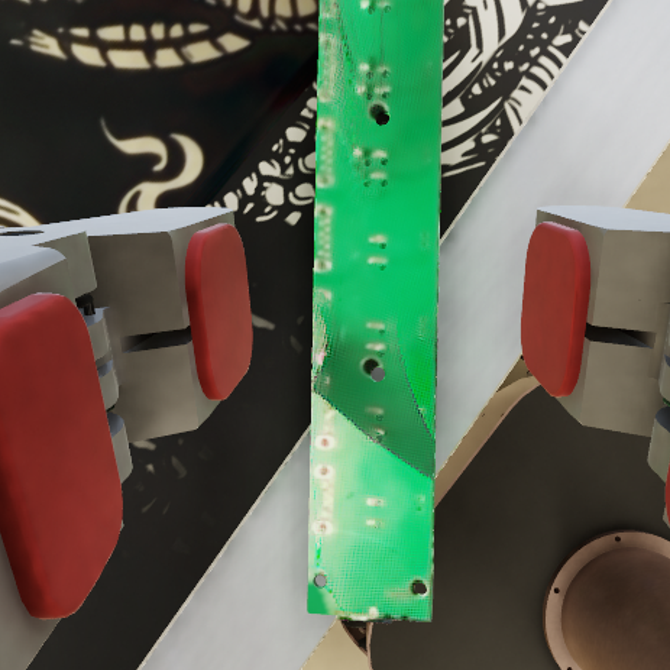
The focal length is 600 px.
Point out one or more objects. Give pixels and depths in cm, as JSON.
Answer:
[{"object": "green circuit board", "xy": [392, 44], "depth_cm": 14.9}]

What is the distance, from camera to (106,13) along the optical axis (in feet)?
0.571

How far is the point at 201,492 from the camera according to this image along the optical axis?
0.512 ft

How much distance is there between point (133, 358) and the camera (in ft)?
0.335

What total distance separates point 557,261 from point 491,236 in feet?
0.184

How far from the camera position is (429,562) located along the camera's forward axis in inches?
5.13

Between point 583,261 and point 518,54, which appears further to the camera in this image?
point 518,54

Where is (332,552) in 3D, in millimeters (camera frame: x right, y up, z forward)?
(-1, -51, 136)

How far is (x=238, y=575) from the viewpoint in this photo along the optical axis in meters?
0.155

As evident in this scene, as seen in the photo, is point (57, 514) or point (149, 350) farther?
point (149, 350)

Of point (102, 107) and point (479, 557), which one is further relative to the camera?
point (479, 557)

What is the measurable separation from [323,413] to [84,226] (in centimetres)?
6.2

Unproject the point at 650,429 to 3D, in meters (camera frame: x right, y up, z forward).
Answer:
(0.054, -0.016, 0.097)

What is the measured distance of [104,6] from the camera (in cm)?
17.4

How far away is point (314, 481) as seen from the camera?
140mm

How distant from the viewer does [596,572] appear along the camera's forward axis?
581 mm

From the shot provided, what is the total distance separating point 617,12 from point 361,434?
135mm
